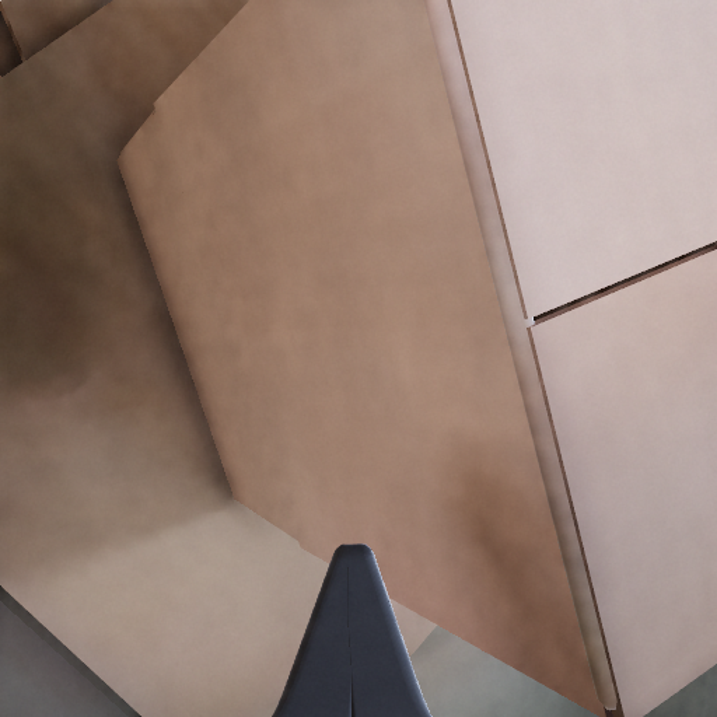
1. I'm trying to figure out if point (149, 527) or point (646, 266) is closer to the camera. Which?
Point (646, 266).
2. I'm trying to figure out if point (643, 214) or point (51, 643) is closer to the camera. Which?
Point (643, 214).
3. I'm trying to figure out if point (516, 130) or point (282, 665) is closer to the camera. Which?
Point (516, 130).
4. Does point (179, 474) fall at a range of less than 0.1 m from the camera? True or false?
False.
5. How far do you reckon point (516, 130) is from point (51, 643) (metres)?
0.272 m.
